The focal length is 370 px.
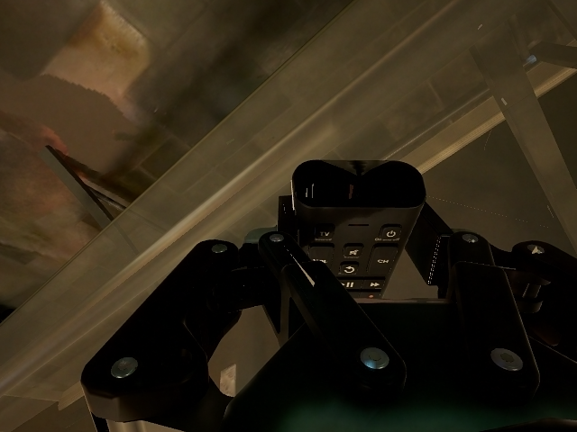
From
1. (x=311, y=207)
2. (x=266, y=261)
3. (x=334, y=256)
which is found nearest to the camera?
(x=266, y=261)

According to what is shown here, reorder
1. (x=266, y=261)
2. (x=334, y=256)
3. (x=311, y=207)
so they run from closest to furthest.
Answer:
(x=266, y=261), (x=311, y=207), (x=334, y=256)

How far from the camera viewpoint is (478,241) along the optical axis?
4.73 inches

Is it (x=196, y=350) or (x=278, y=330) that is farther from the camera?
(x=278, y=330)

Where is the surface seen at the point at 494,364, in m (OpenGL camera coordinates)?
(0.039, -0.028, -0.070)

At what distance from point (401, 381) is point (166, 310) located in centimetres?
5.5

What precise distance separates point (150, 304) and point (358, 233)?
86 millimetres

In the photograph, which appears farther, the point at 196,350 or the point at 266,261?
the point at 266,261

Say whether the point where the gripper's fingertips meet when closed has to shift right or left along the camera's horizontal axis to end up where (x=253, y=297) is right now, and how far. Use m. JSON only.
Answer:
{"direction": "left", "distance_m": 0.038}

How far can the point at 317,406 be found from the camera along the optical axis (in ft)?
0.224

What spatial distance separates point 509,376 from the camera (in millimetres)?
67

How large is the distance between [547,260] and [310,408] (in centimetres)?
8.8

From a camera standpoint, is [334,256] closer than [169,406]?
No

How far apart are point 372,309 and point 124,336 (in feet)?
0.191

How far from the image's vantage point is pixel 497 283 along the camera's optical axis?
0.093 m

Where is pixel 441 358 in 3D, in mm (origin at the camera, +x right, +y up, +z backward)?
(32, -30, -79)

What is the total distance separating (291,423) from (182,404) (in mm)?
23

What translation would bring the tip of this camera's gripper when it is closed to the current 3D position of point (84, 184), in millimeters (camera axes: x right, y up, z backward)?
(-588, 84, -856)

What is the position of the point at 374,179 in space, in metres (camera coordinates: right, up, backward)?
(0.033, 0.014, -0.143)

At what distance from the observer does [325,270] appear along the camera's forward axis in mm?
97

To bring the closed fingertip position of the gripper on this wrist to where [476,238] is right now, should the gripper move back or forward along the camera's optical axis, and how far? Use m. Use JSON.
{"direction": "back", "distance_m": 0.048}

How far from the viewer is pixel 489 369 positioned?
69 mm

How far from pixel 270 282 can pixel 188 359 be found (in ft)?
0.151

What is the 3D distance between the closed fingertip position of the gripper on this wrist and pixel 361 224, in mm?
25

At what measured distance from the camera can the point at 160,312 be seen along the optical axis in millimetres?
88

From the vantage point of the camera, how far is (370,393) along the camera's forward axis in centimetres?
6.7

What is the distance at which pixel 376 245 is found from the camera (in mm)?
153
